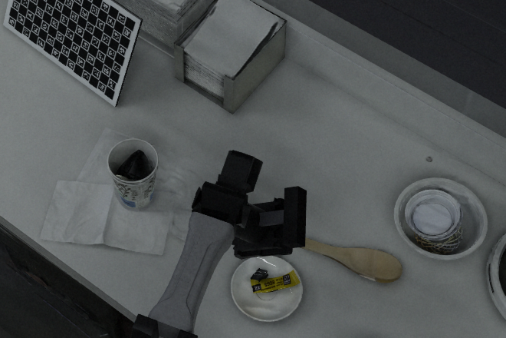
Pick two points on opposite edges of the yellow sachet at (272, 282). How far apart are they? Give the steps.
Real size ≈ 7.9 cm
Edge pixels: (252, 287), (297, 277)
Size in pixels = √((297 - 252)² + (287 - 277)²) = 46 px
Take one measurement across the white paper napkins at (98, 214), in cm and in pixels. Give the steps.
Real size ≈ 21.8 cm
Edge pixels: (49, 208), (168, 224)
Size in pixels = √((168 - 49)² + (224 - 208)²) = 120 px
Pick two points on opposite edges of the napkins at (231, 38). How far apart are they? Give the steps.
Real size ≈ 15.8 cm
Edge pixels: (210, 70), (255, 3)
Size in pixels = √((255 - 210)² + (70 - 3)²) = 81 px
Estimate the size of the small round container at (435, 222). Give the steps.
Real size ≈ 9.1 cm
Edge pixels: (404, 213), (459, 213)
Size in pixels = 459 - 404 = 55 px
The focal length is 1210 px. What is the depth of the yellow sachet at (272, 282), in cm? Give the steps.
Distance = focal length · real size / size in pixels = 1210 · 7.9 / 46 = 207.8 cm
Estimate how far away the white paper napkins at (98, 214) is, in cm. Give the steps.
Distance = focal length · real size / size in pixels = 1210 · 21.8 / 120 = 219.8 cm
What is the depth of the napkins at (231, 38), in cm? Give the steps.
Distance = focal length · real size / size in pixels = 1210 · 15.8 / 81 = 236.0 cm
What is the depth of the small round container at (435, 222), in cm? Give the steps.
Distance = focal length · real size / size in pixels = 1210 · 9.1 / 55 = 200.2 cm
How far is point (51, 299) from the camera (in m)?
2.362
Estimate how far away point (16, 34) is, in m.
2.415
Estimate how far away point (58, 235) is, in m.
2.146
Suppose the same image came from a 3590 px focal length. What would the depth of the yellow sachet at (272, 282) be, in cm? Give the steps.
Distance = focal length · real size / size in pixels = 3590 · 7.9 / 46 = 616.5 cm
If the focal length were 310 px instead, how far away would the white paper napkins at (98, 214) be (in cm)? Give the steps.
Distance = focal length · real size / size in pixels = 310 · 21.8 / 120 = 56.3 cm
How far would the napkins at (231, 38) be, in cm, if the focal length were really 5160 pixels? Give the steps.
Distance = focal length · real size / size in pixels = 5160 · 15.8 / 81 = 1006.5 cm
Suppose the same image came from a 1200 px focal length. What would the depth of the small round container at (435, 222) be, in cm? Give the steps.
Distance = focal length · real size / size in pixels = 1200 · 9.1 / 55 = 198.5 cm
